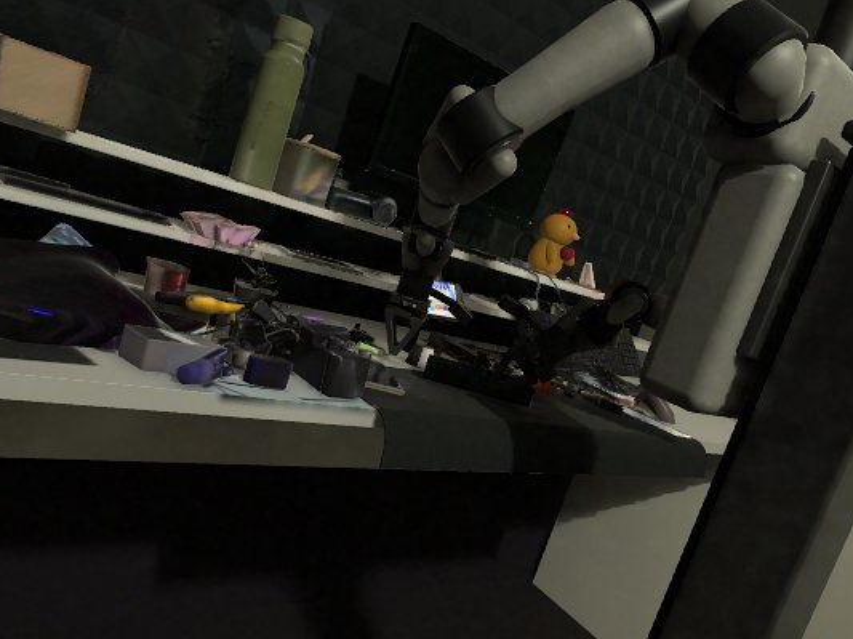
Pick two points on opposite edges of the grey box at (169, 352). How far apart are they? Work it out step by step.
True size: about 11.4 cm
Edge pixels: (120, 345), (225, 360)
Size in the image = sqrt((225 - 120)^2 + (360 - 345)^2) = 106 px
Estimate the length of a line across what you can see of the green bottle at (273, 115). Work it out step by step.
True size: about 7.0 cm
Edge pixels: (248, 107), (291, 121)
Size in the image = sqrt((291 - 248)^2 + (121 - 107)^2) = 45 px
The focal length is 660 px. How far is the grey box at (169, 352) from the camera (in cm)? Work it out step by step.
Depth = focal length * true size / size in the image = 660 * 11.4 / 106 = 71.0 cm
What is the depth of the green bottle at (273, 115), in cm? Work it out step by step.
Depth = focal length * true size / size in the image = 660 * 7.0 / 45 = 102.7 cm
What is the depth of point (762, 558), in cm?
68.6
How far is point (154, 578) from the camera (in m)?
1.41
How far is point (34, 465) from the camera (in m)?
1.20
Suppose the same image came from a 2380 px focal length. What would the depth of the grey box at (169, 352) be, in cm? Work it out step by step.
Depth = focal length * true size / size in the image = 2380 * 11.4 / 106 = 256.0 cm
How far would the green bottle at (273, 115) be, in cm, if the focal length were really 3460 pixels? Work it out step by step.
Depth = focal length * true size / size in the image = 3460 * 7.0 / 45 = 538.2 cm
